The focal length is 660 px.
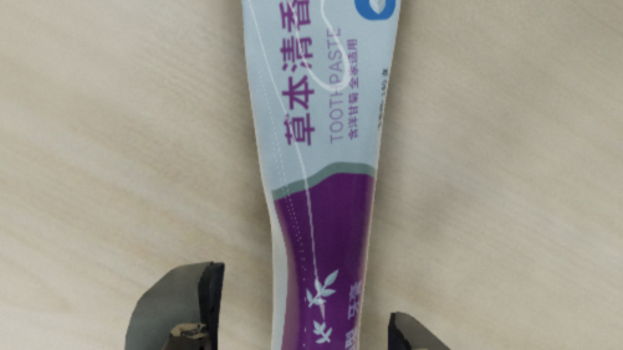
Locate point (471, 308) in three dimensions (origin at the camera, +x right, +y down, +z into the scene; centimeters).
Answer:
(5.4, 4.5, 22.7)

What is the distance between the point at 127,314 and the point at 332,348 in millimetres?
75

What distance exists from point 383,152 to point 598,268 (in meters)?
0.085

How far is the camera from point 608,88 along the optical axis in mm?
189

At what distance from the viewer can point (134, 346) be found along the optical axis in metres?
0.155

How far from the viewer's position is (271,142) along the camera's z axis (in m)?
0.169

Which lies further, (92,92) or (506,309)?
(506,309)

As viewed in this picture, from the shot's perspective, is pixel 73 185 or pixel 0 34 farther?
pixel 73 185

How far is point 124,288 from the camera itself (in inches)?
8.60

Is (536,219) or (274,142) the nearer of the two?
(274,142)

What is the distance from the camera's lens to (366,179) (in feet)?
0.586

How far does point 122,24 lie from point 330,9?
57 millimetres

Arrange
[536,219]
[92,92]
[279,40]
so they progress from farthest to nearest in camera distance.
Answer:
[536,219] > [92,92] > [279,40]

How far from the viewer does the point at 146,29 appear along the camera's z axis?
176 millimetres

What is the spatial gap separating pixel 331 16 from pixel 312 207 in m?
0.050

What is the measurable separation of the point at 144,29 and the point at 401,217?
96 mm

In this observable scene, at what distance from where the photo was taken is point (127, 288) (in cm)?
21.8

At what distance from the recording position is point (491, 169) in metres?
0.200

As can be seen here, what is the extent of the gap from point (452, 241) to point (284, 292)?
0.188 feet

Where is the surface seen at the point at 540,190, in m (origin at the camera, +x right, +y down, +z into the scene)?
(0.070, 0.005, 0.205)

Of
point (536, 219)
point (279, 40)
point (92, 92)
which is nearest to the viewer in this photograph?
point (279, 40)

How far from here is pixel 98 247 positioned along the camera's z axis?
21.0 centimetres

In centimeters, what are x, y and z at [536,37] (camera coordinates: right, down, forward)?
(6.1, -3.8, 18.1)
